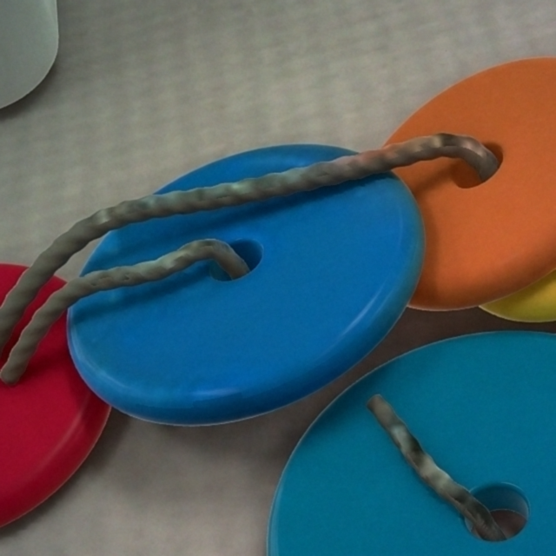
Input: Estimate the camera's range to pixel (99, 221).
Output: approx. 454mm
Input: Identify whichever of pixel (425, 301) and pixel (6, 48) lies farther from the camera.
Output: pixel (6, 48)
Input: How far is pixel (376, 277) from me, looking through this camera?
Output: approx. 420mm
